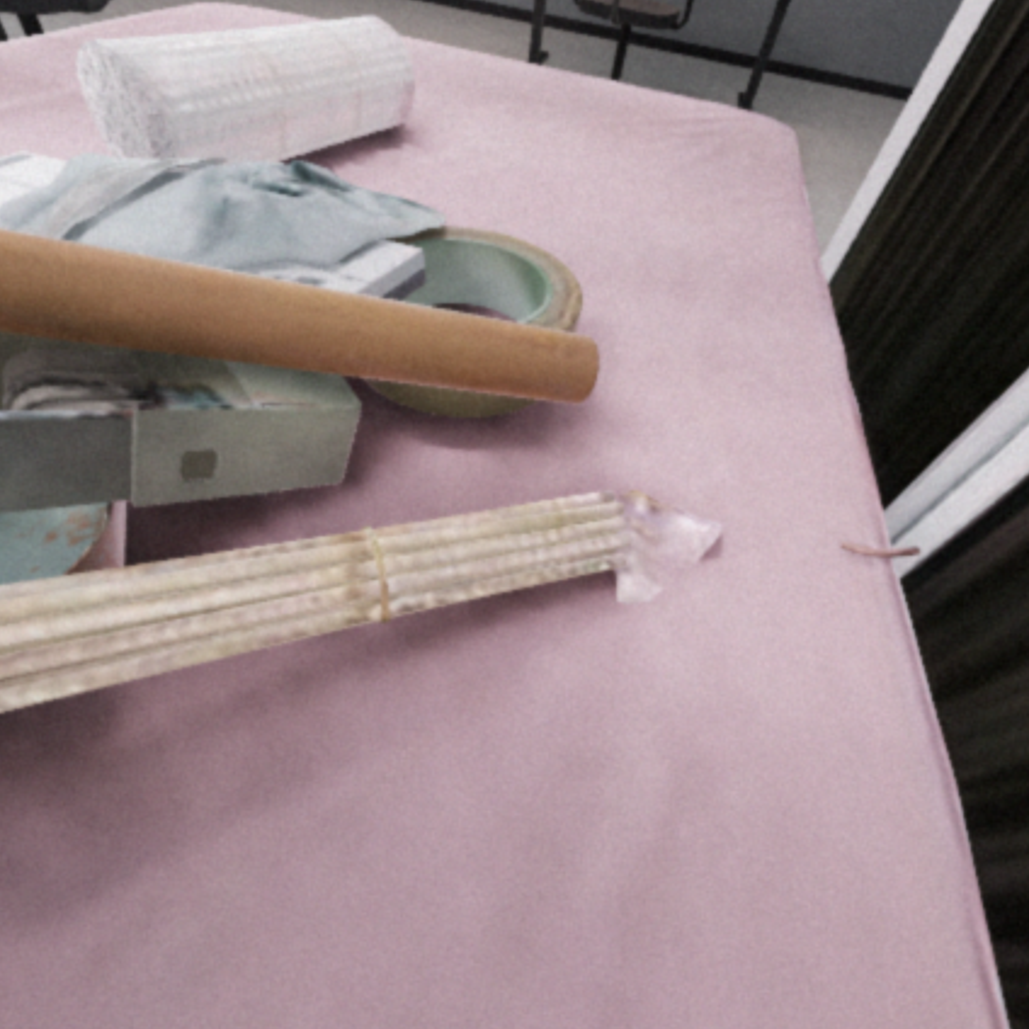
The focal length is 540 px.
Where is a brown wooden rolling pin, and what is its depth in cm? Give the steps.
Position in the image: (141, 299)
Opposite edges: (151, 351), (168, 259)
Size in pixels = √((168 − 151)² + (351 − 259)²) = 94 px
True size ≈ 2.6 cm
Depth = focal length × true size / size in pixels = 540 × 2.6 / 94 = 14.9 cm
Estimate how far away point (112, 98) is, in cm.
30.7
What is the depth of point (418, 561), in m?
0.15
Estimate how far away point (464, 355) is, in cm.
18.2
